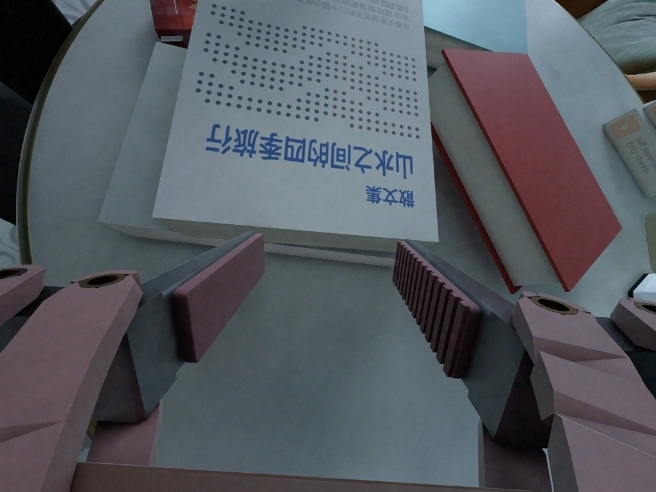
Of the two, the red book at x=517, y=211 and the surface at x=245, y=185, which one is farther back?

the red book at x=517, y=211

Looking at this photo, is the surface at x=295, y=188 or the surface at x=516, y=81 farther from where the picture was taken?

the surface at x=516, y=81

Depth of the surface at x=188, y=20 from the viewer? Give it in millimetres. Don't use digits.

two hundred sixteen millimetres

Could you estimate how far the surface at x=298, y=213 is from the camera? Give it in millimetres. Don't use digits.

one hundred thirty-five millimetres

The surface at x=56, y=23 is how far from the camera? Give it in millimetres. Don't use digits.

three hundred forty-nine millimetres

